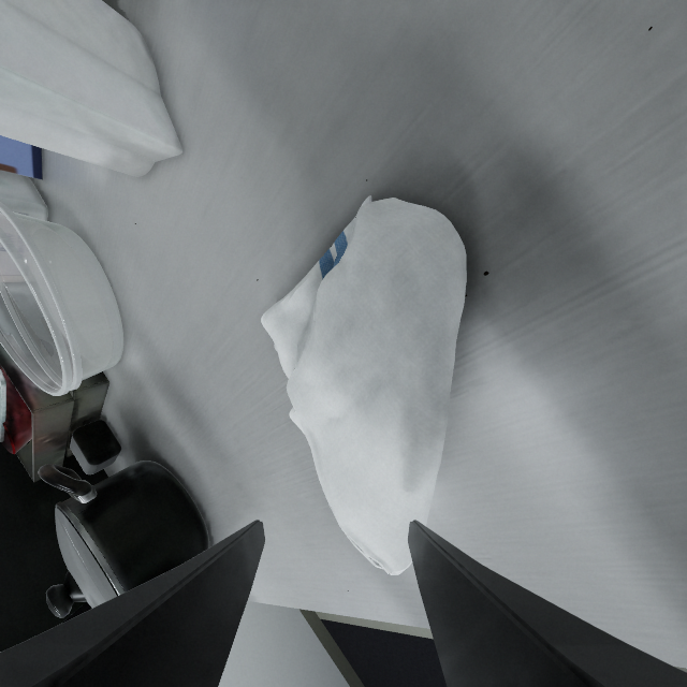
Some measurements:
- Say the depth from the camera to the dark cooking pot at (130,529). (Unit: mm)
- 316 mm
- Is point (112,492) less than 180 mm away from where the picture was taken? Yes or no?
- no
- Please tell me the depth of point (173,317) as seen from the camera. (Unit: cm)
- 27 cm
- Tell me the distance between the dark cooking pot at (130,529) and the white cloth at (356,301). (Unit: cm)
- 48 cm
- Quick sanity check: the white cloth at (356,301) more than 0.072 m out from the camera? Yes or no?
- yes
